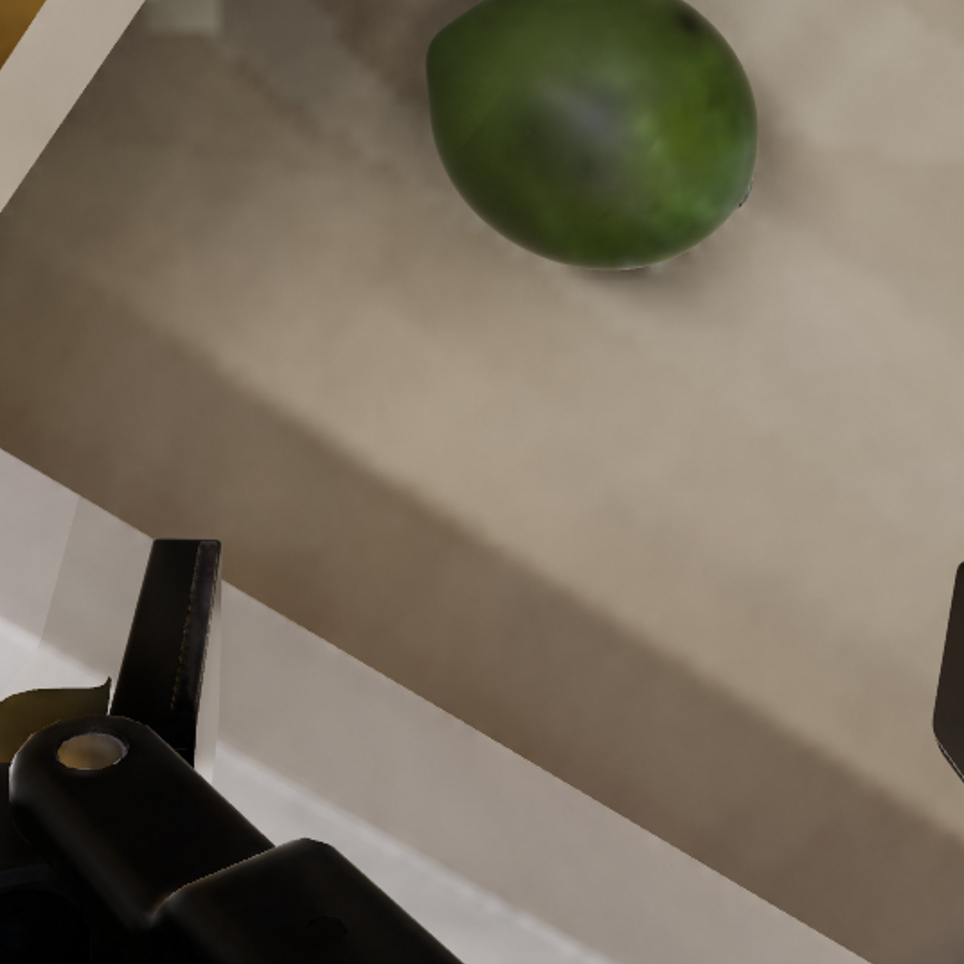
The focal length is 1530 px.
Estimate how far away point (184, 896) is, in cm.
9.2
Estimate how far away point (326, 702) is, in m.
0.224
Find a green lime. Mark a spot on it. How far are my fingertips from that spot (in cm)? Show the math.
Where the fingertips would meet: pixel (570, 592), depth ≈ 17.0 cm
Green lime: pixel (635, 132), depth ≈ 27.8 cm
Forward = object depth − fingertip depth = 27.8 − 17.0 = 10.8 cm
Right of the fingertips ≈ 2.8 cm
Down from the fingertips ≈ -6.3 cm
Distance = √(forward² + right² + down²) = √(10.8² + 2.8² + (-6.3)²) = 12.8 cm
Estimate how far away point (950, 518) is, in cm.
38.0
